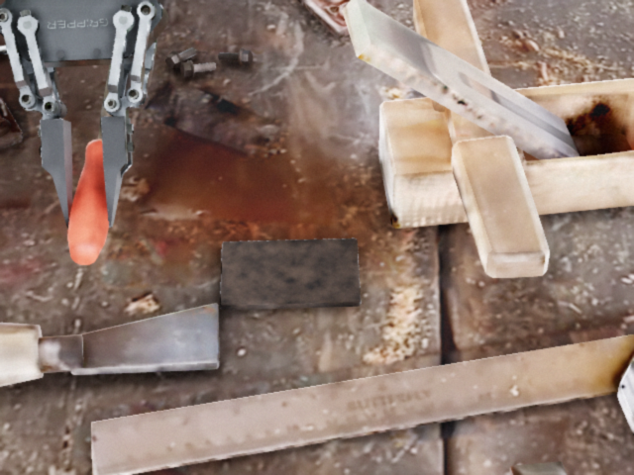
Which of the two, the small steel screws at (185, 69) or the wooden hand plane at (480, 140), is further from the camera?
The small steel screws.
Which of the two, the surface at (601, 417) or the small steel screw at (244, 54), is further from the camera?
The small steel screw at (244, 54).
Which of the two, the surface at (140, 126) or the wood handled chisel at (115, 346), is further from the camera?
The surface at (140, 126).
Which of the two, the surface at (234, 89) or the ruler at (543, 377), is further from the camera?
The surface at (234, 89).
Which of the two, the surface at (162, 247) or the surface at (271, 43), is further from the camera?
The surface at (271, 43).
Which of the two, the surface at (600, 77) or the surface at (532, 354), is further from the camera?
The surface at (600, 77).
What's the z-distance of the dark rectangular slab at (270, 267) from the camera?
88.5 cm.
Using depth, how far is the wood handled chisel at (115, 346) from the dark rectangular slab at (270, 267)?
11.0 cm.
